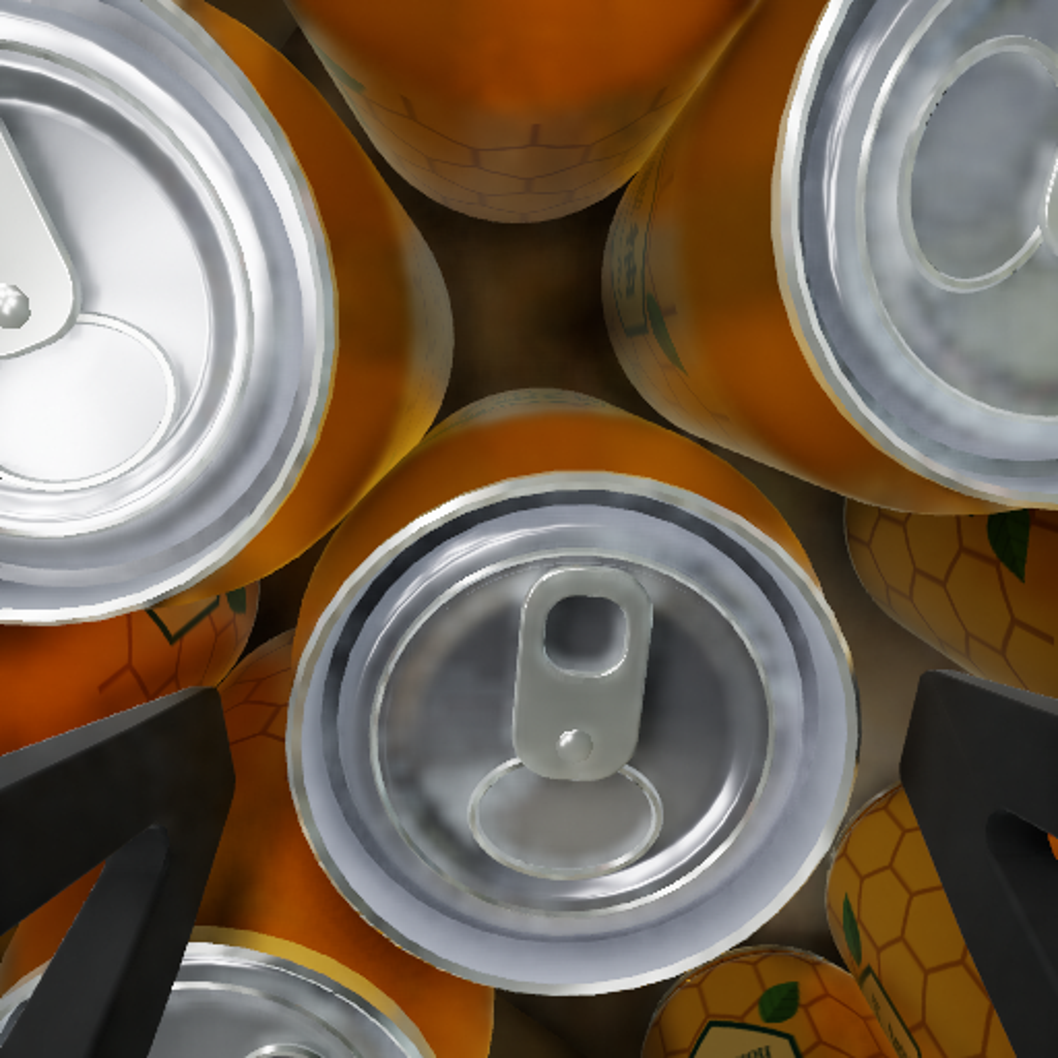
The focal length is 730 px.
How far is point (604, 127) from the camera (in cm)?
8.6
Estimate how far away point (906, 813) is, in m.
0.16
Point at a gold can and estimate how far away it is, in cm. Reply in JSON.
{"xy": [635, 689], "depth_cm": 7.3}
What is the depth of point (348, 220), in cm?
6.8
